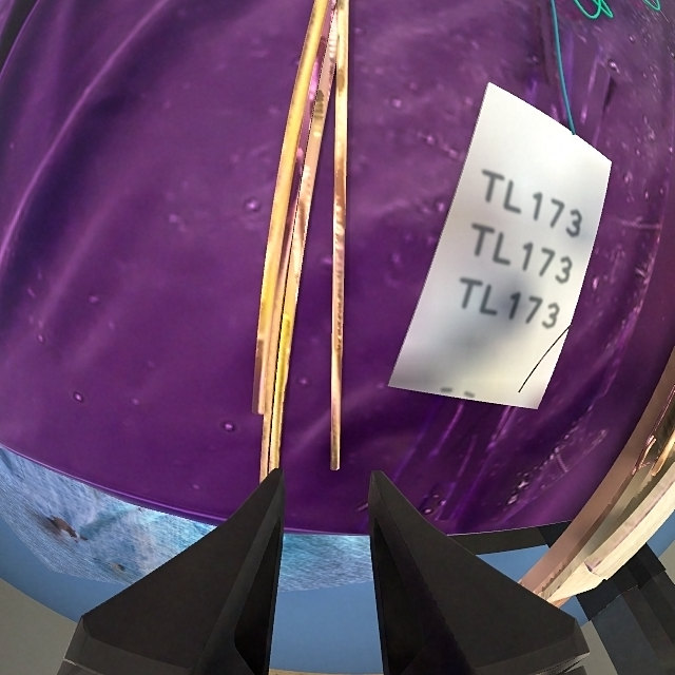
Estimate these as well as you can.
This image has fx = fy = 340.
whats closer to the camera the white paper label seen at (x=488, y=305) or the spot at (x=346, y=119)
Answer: spot at (x=346, y=119)
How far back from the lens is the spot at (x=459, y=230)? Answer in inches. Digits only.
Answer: 4.4
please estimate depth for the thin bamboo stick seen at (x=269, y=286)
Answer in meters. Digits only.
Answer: 0.115
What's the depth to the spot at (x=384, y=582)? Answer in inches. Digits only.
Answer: 3.0
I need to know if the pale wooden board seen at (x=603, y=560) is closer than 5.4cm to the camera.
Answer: no
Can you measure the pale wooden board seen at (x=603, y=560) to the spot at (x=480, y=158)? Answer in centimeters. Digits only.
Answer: 22.3
